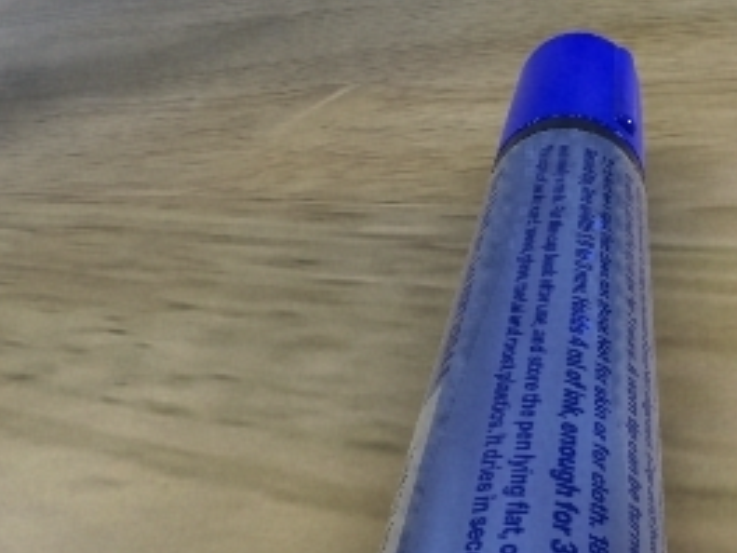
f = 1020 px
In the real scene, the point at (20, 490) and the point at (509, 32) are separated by 15 cm, point to point.
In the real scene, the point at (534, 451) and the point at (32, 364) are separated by 10 cm, point to point.
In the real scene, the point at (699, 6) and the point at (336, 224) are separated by 9 cm, point to point.
